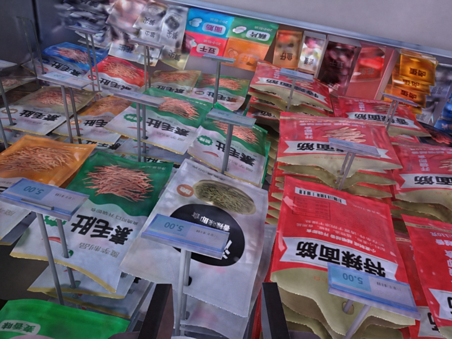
- Where does the spot at 119,322 sit, left or right, with respect to the gripper?
- My answer: left.
- Looking at this frame, how far are the fingertips from the spot at 313,243, in mm?
- It measures 327 mm.
- Which way in the onboard image, up or down, gets the tool pointing at the spot at 119,322?
- Looks like down.
- From the jaws, how far left or right is the spot at 11,253, in mm?
- Maybe 279 mm left.
- From the tips of the fingers, how far forward along the approach axis is the spot at 11,253, in mm?
- Approx. 286 mm.
- Would a 100 mm advance of the TCP along its approach vector fall short of the spot at 119,322? Answer yes or no.
- yes
